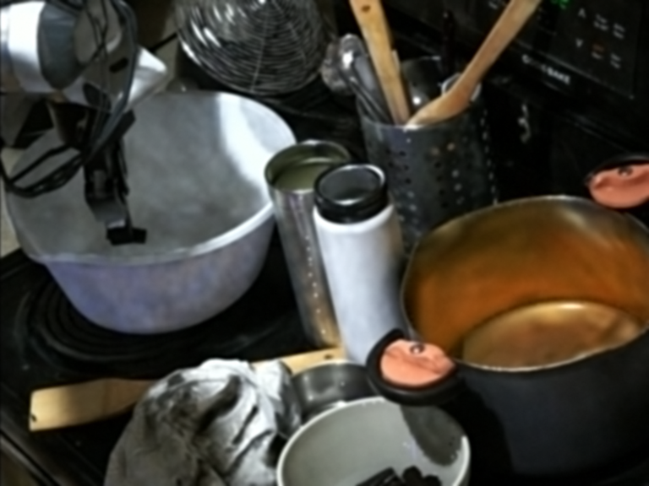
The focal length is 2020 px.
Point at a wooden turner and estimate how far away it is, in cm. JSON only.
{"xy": [391, 78], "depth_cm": 188.5}
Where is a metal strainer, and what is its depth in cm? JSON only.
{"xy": [324, 37], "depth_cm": 189.0}
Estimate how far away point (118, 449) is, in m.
1.736
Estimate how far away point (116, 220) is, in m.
1.876
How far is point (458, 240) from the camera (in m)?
1.785
